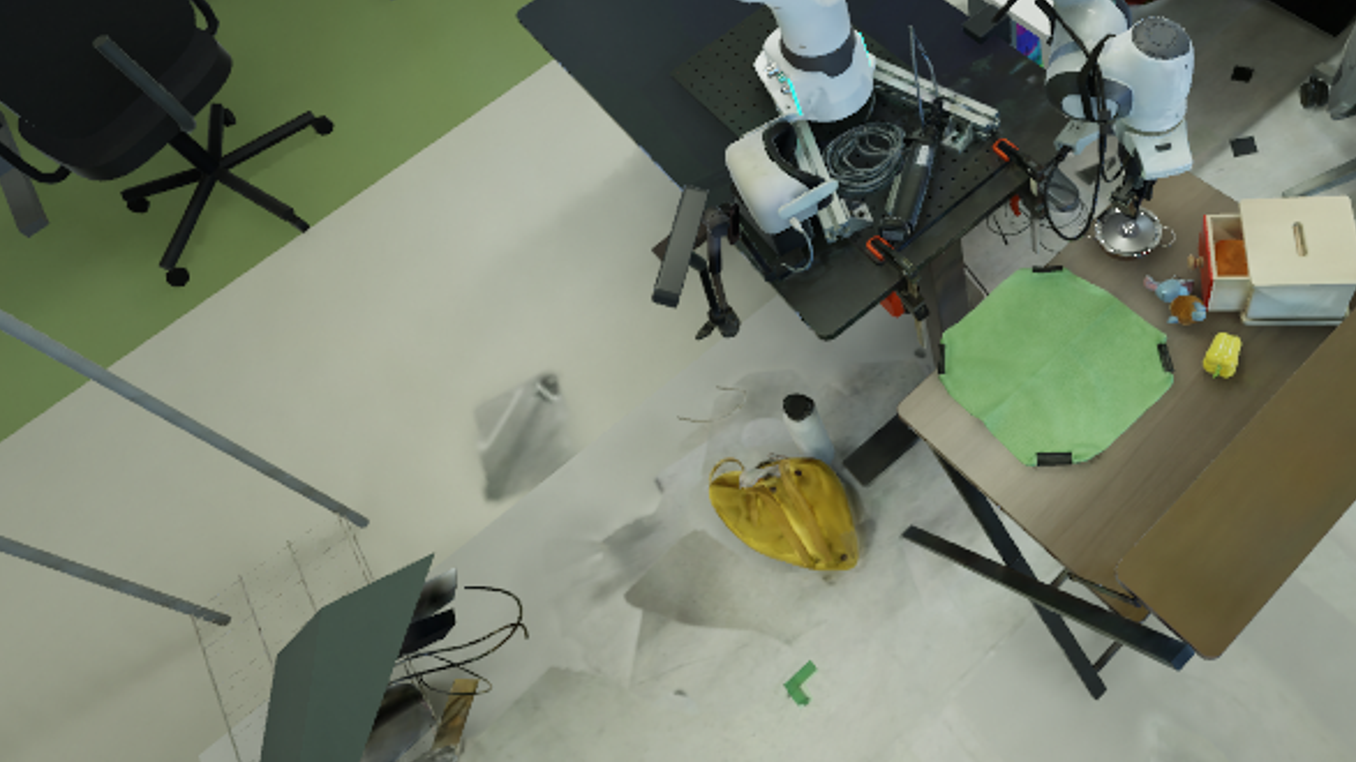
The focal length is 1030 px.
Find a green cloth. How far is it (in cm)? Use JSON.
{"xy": [1036, 382], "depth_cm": 152.8}
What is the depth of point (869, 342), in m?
2.41
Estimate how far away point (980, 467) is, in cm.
147.9
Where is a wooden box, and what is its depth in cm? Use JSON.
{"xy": [1306, 269], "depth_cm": 142.9}
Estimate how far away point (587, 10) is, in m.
2.05
